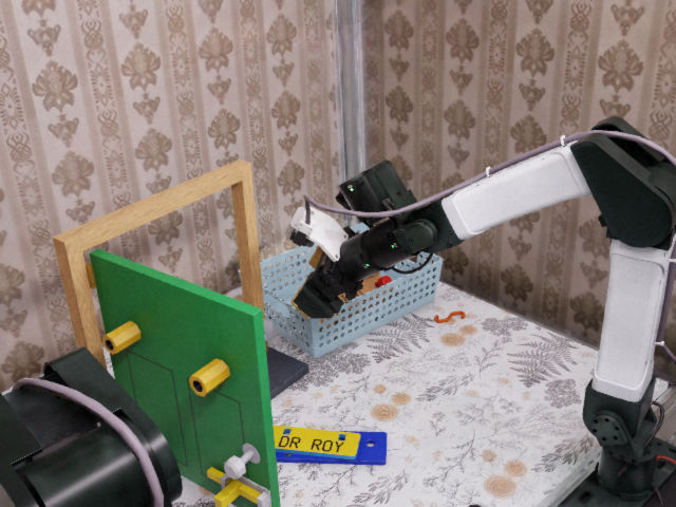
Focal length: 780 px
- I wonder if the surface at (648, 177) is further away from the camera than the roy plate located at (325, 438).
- nope
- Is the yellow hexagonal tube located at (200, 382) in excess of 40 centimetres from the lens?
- yep
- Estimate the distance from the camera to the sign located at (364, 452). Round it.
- about 102 centimetres
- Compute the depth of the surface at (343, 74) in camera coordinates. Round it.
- about 147 centimetres
